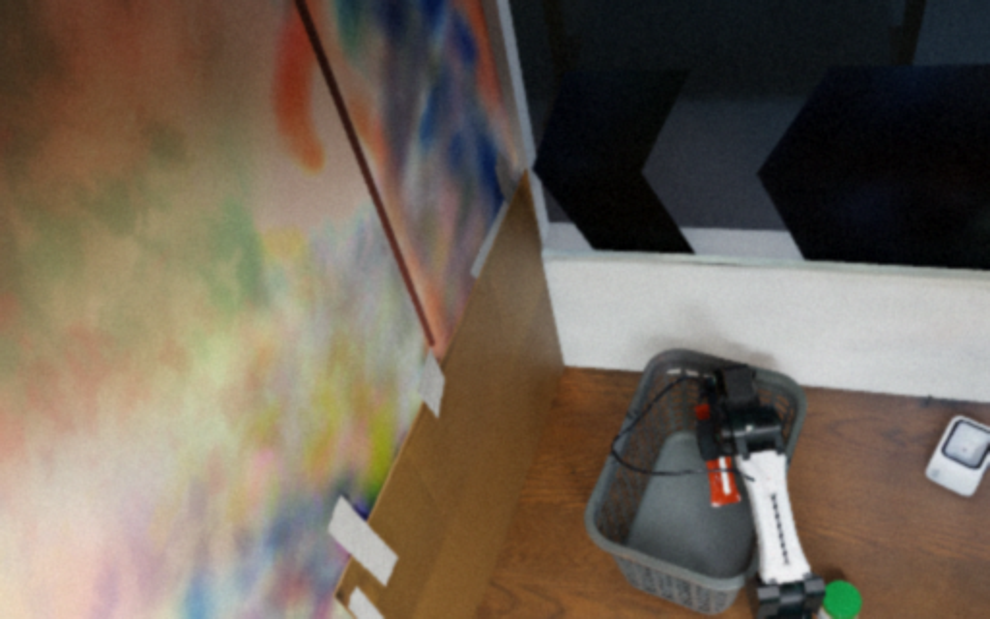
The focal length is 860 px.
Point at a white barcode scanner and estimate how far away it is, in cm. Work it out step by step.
Pixel: (967, 447)
Endpoints: (947, 487), (979, 423)
Span in the image = √((979 − 947)² + (487 − 423)²) = 72 px
Physical span ≈ 13.8 cm
Depth = focal length × physical span / span in the image = 860 × 13.8 / 72 = 164.8 cm
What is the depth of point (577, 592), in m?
1.697
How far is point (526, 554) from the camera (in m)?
1.767
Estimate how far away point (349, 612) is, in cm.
119.5
